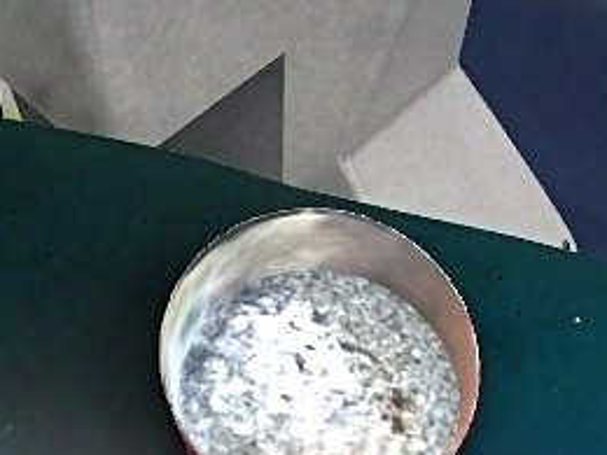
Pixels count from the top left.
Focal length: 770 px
pixel (31, 73) camera depth = 32.1 cm.
pixel (566, 404)/pixel (22, 173) closer to camera = Pixel (566, 404).
viewer distance to pixel (40, 173) = 27.4 cm.
d(pixel (22, 173), pixel (31, 73)) = 6.9 cm.
pixel (40, 173) to pixel (309, 437) straight line = 14.2 cm.
camera range to pixel (197, 80) = 33.1 cm.
camera-to-pixel (372, 320) distance = 23.1 cm.
distance from camera to pixel (309, 437) = 21.0 cm.
